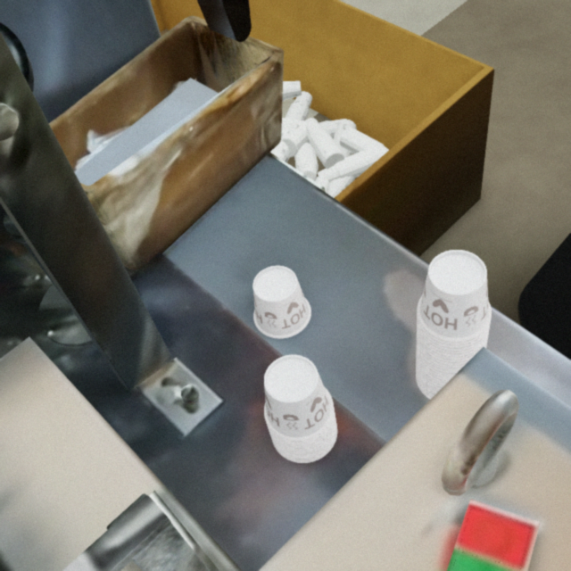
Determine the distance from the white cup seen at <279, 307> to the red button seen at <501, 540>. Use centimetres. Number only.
30.5
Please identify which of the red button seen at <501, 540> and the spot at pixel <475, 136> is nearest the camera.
red button seen at <501, 540>
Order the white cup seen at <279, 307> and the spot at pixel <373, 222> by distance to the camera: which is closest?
white cup seen at <279, 307>
